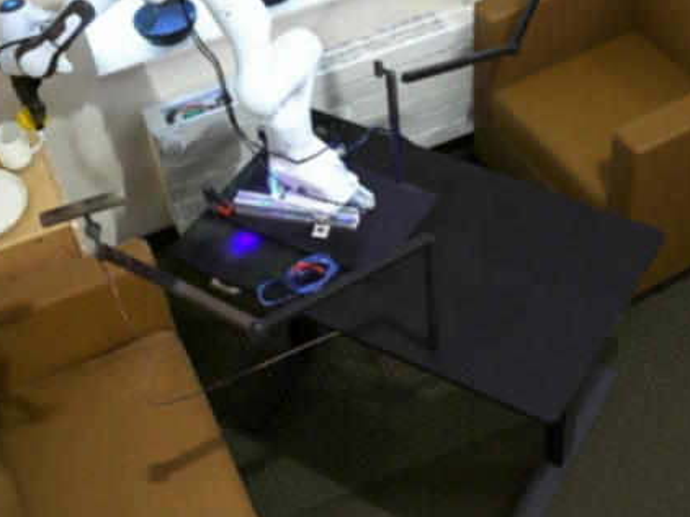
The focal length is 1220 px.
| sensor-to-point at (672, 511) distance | 3.19m |
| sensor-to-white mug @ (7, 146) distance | 3.08m |
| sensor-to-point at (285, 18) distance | 3.47m |
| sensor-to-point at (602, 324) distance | 2.65m |
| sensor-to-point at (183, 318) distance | 3.73m |
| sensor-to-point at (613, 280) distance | 2.73m |
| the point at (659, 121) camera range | 3.13m |
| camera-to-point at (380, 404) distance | 3.47m |
